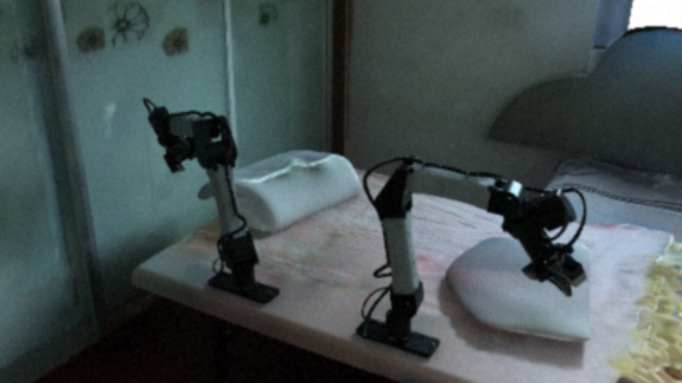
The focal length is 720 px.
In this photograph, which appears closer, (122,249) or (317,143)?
(122,249)

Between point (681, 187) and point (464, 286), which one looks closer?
point (464, 286)

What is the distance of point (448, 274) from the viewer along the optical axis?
6.593 ft

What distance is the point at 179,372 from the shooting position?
229.0cm

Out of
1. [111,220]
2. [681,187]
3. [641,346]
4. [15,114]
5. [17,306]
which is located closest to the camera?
[641,346]

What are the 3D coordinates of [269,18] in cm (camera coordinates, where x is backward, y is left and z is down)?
(-302.6, 30.1, -72.2)

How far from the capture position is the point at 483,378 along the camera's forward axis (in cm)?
164.4

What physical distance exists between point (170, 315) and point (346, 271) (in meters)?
0.85

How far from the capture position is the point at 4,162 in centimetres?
204.4

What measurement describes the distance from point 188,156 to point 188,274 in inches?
15.00

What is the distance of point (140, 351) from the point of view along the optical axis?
2392 millimetres

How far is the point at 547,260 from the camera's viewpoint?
1.52m

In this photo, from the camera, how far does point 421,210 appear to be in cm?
247.5

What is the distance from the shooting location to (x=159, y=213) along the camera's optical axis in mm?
2599

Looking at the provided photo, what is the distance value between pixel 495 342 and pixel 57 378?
4.566 feet

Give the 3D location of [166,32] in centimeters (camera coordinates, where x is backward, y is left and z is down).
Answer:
(-245.2, 59.4, -54.1)

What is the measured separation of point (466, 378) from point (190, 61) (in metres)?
1.54
